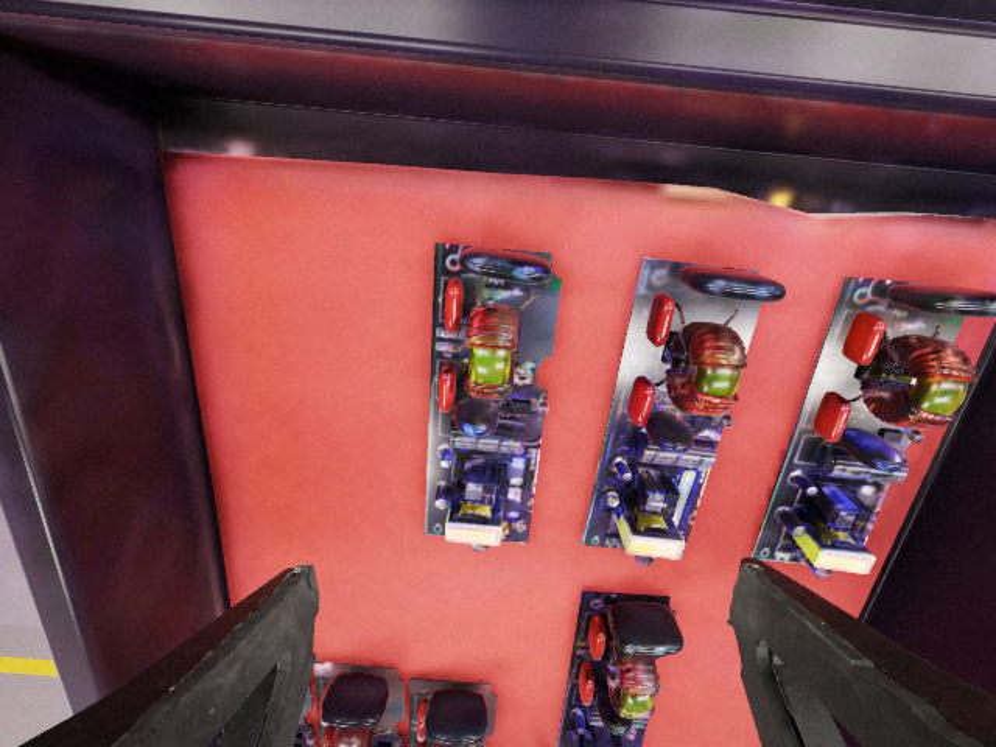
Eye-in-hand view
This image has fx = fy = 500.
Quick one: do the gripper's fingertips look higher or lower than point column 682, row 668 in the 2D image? higher
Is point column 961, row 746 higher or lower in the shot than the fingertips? lower
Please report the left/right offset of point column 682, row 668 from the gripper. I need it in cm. right: 12.0 cm
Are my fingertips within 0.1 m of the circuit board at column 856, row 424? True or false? false
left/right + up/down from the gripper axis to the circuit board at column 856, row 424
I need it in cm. right: 18.5 cm and down: 5.8 cm
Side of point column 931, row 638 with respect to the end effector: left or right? right
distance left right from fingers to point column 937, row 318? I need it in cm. right: 20.8 cm
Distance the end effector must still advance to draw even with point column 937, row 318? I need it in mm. 165 mm
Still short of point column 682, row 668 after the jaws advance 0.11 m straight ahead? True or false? true
